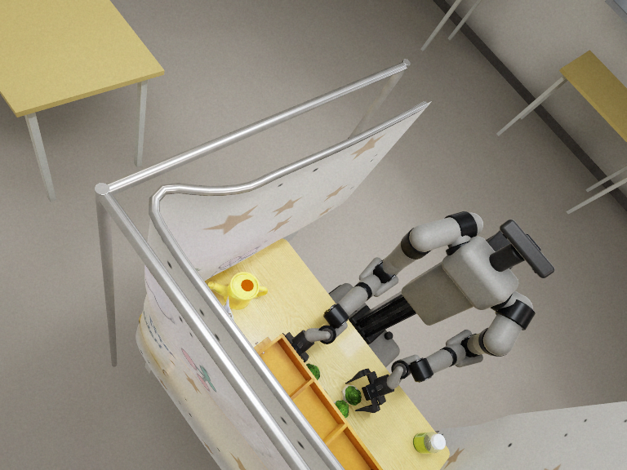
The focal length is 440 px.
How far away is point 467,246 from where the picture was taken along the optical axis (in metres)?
1.286

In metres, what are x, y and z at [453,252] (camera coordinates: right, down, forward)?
(0.424, 0.053, 1.318)

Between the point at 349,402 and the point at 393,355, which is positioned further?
the point at 393,355

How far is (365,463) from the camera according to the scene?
1.074 metres

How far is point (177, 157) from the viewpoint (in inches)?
29.84

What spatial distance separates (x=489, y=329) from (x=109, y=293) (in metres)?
1.061

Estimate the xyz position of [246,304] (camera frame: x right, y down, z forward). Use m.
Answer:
(-0.227, 0.235, 1.467)

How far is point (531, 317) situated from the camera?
1280 millimetres

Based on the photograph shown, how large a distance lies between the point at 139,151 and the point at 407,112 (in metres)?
1.682

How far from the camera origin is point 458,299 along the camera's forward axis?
55.43 inches

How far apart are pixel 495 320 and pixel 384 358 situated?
100.9cm

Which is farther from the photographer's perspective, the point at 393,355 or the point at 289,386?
the point at 393,355

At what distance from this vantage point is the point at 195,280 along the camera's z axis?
2.229 feet

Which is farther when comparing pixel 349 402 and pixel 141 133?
pixel 141 133

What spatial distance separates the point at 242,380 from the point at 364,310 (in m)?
1.617

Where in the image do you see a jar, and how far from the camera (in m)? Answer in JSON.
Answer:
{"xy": [422, 444], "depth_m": 1.464}

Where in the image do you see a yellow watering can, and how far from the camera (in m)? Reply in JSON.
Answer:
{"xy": [243, 287], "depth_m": 1.511}

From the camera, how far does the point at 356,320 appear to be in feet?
7.098

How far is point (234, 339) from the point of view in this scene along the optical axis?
66.7 centimetres
